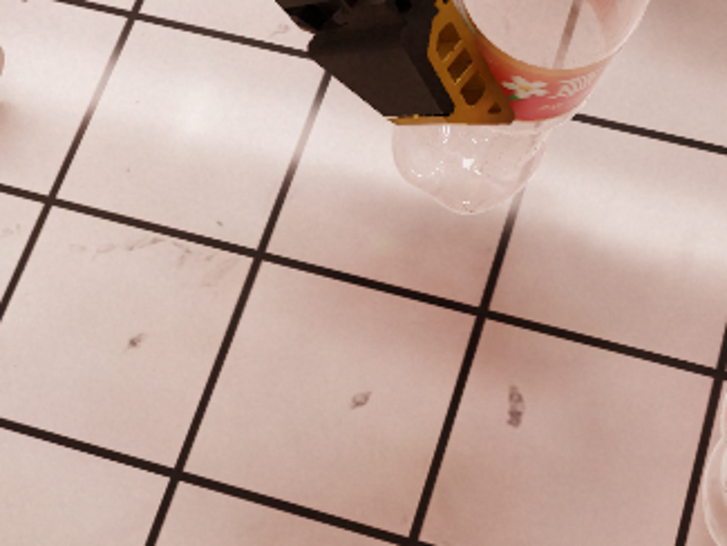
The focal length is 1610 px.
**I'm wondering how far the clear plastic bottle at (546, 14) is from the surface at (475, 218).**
About 211 millimeters.

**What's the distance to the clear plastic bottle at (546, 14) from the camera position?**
About 491 millimeters.

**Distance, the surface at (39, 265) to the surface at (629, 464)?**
About 267 millimeters.

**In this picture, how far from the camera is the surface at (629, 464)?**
About 645 millimeters.

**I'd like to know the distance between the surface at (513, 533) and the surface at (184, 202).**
About 204 millimeters.

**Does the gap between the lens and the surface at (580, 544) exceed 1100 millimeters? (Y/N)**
N.

